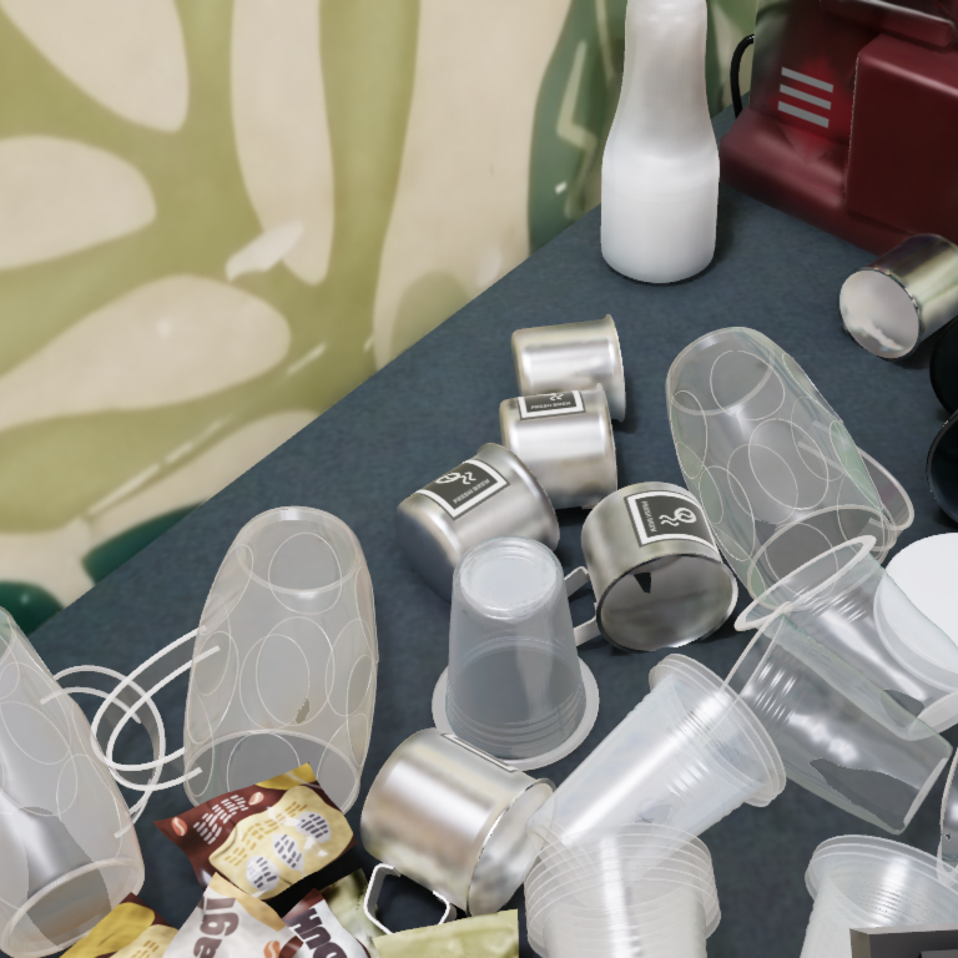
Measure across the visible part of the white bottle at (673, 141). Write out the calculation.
Physical span ≈ 5.9 cm
Endpoints: (606, 141), (715, 141)
Span in the image = 715 − 606 = 109 px
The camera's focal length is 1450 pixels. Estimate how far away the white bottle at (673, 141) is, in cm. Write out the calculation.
Distance from the camera = focal length × physical span / span in the image = 1450 × 5.9 / 109 = 78.5 cm
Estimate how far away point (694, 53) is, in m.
0.736
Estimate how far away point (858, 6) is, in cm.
77.1
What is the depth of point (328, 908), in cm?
51.7
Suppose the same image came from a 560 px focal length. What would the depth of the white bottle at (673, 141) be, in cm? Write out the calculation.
Distance from the camera = focal length × physical span / span in the image = 560 × 5.9 / 109 = 30.3 cm
